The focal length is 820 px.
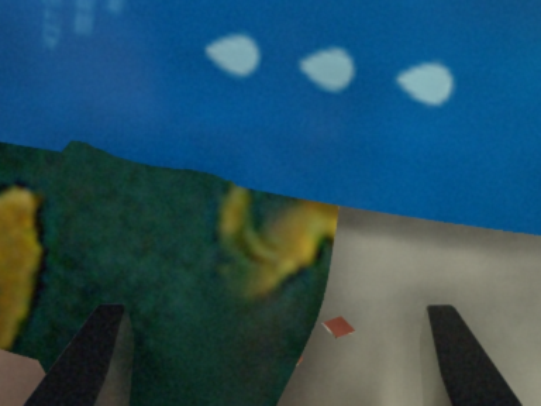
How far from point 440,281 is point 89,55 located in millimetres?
69

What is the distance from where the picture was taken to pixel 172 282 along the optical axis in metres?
0.14

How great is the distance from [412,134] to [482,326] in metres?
0.04

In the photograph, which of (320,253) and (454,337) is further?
(320,253)

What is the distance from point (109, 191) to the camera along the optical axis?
0.14 meters

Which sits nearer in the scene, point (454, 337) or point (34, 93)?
point (454, 337)

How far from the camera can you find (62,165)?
13.6 centimetres

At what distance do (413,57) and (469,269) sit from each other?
0.04m

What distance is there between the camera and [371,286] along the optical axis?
14.2 cm

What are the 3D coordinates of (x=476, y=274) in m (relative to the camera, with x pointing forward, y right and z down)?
(0.138, 0.035, 0.012)

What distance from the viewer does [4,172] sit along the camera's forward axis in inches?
5.47

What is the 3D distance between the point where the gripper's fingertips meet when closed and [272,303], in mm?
8

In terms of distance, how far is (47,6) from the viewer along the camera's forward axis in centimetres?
13.2

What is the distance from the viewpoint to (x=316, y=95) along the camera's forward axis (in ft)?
0.41

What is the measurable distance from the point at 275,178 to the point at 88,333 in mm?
37

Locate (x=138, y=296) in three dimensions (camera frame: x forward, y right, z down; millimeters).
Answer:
(137, -22, 16)

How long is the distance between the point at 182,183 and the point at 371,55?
0.04 meters

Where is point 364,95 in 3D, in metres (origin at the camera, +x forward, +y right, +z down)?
(0.124, 0.014, -0.016)

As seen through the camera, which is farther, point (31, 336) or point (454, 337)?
point (31, 336)

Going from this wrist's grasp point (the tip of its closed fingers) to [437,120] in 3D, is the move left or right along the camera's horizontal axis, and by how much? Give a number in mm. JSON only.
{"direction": "right", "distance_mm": 24}

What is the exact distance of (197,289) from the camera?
0.441 feet

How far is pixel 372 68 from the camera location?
123 millimetres

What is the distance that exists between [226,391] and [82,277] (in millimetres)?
31

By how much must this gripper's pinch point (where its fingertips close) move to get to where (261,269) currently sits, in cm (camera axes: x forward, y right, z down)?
(0.6, -0.2, -0.8)
